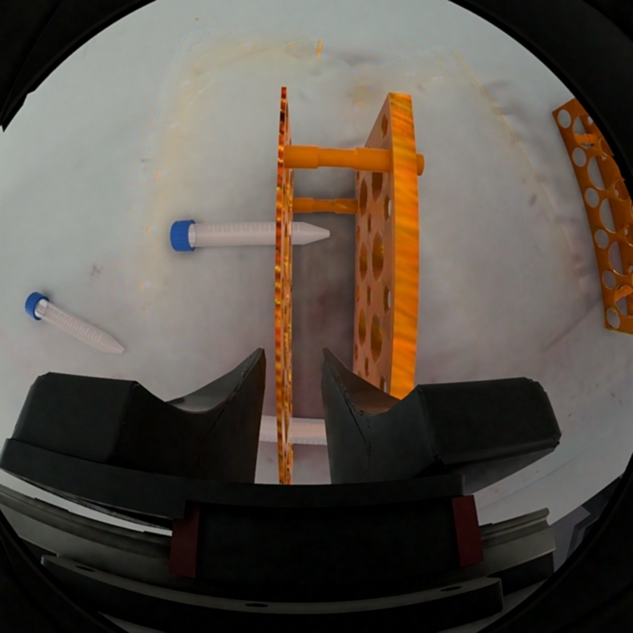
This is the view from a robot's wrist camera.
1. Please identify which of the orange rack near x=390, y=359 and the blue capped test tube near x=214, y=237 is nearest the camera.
The orange rack.
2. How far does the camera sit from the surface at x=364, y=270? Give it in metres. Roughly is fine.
Approx. 0.19 m.
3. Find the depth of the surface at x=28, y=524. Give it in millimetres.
Approx. 25 mm.
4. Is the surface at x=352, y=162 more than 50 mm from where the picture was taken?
Yes.
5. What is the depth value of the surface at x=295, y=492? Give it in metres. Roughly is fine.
Approx. 0.03 m.
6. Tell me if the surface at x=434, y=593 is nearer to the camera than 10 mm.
No.
